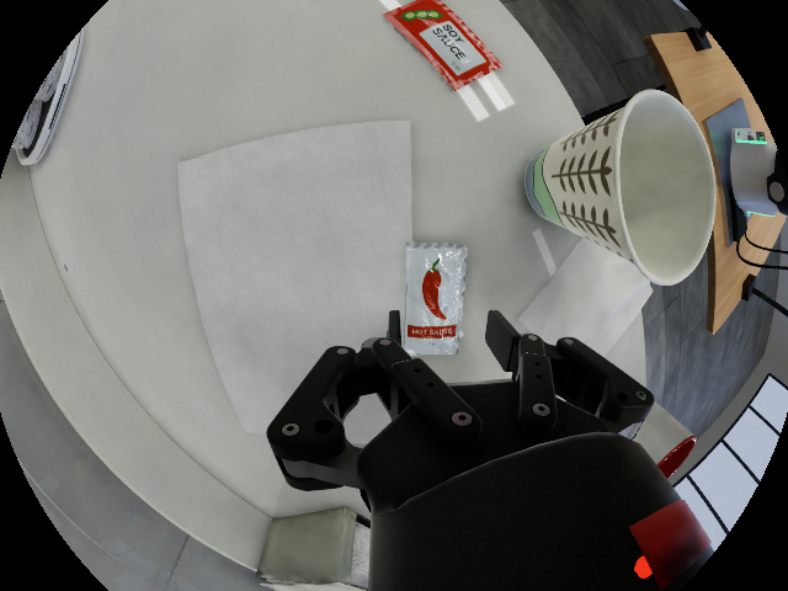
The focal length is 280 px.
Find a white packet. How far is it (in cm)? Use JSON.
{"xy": [435, 291], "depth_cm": 19.9}
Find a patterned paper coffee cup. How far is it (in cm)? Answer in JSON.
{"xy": [666, 184], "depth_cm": 10.3}
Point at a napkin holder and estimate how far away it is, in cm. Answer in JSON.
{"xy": [289, 552], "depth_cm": 25.9}
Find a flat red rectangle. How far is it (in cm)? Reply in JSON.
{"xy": [438, 42], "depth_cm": 14.1}
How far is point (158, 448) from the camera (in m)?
0.25
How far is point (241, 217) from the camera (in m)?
0.18
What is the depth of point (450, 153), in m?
0.17
